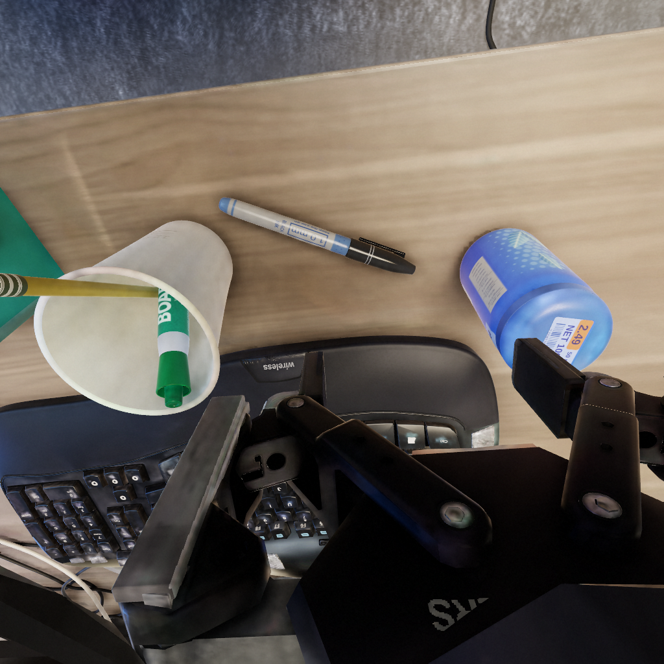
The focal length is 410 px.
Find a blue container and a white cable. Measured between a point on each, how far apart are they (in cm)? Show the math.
Blue container: at (499, 262), depth ≈ 23.9 cm
White cable: at (100, 607), depth ≈ 53.8 cm
Gap across the image ≈ 57.2 cm
Depth gap = 53.8 - 23.9 = 29.9 cm
Straight-line distance = √(gap across the image² + depth gap²) = √(57.2² + 29.9²) = 64.5 cm
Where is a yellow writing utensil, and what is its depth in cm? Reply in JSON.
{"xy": [83, 288], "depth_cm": 17.4}
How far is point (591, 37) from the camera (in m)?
0.22
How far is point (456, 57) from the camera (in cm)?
22.3
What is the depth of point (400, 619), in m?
0.06
